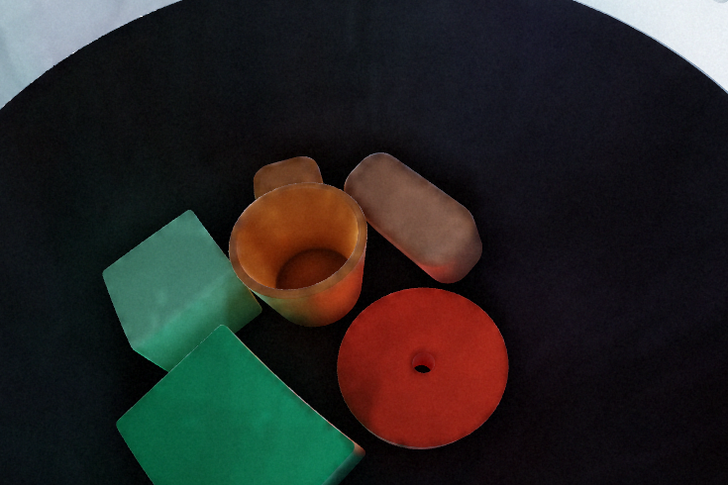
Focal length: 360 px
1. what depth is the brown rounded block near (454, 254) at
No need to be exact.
3 inches
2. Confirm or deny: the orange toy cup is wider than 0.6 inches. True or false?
true
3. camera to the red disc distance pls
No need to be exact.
2 inches
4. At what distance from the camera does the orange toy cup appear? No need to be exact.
3 inches
